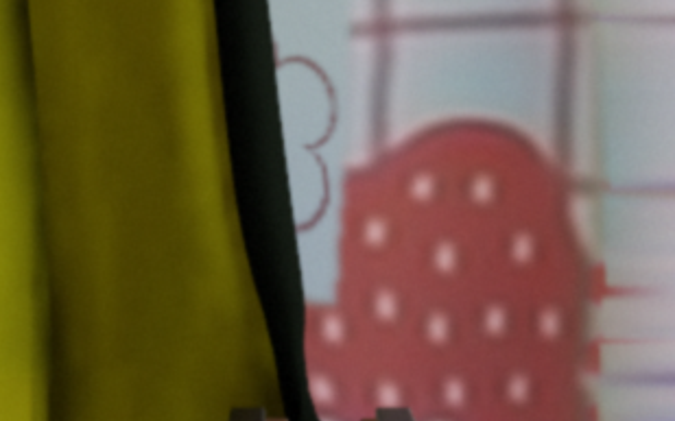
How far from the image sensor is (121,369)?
0.266m

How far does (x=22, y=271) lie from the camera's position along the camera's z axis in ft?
0.944

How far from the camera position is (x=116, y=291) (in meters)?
0.267

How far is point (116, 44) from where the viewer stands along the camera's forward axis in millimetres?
267

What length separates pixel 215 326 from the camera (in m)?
0.245

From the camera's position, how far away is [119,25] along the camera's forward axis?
10.49 inches

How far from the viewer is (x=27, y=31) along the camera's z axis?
0.988 feet

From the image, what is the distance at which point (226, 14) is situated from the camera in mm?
242

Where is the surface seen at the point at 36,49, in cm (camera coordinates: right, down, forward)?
(-5.4, -2.9, 29.4)

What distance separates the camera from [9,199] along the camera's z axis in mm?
292
